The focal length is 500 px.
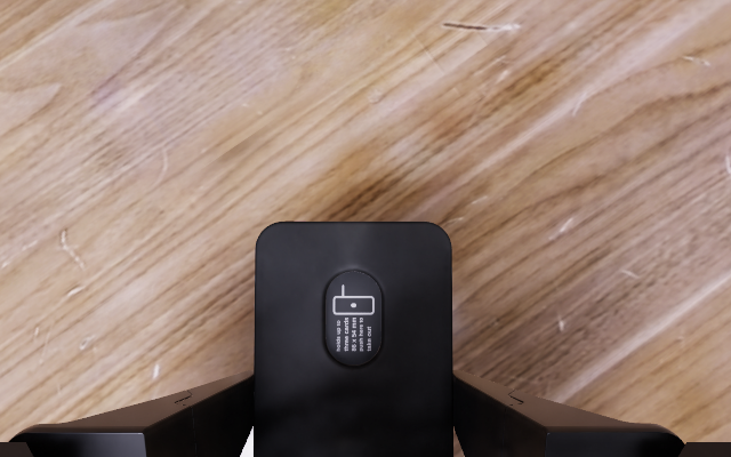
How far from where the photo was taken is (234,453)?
0.147 m

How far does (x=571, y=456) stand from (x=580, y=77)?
7.84 inches

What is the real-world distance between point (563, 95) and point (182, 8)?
19.3cm

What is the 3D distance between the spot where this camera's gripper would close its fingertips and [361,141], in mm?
117

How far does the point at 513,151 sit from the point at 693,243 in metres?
0.094

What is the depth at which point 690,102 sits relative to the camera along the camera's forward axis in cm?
24.5

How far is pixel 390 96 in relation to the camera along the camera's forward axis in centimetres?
24.5

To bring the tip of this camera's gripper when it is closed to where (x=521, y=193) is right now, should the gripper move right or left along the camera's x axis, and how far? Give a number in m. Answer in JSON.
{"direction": "right", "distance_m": 0.076}

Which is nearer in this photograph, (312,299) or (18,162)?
(312,299)

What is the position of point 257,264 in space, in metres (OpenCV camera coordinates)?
(-0.035, 0.012, 0.164)

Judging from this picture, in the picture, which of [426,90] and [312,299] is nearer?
[312,299]

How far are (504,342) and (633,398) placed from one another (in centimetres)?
6.3

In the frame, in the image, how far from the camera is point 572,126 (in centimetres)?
24.4

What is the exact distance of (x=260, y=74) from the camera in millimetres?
247

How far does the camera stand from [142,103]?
24.5cm

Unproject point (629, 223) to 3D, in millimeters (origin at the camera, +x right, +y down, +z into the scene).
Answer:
(125, -2, 238)

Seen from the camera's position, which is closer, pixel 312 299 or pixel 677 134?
pixel 312 299

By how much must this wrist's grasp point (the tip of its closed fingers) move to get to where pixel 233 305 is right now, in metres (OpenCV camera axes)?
(-0.059, -0.017, 0.060)

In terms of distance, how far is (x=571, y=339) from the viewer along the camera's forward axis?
0.758 ft

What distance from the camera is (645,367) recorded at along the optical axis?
23.0 centimetres

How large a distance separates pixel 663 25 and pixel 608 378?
0.174 m

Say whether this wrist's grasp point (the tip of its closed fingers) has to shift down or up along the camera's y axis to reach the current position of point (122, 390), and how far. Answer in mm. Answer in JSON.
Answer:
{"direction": "down", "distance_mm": 21}

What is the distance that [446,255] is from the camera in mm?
165

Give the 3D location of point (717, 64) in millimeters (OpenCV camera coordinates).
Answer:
(173, -80, 247)
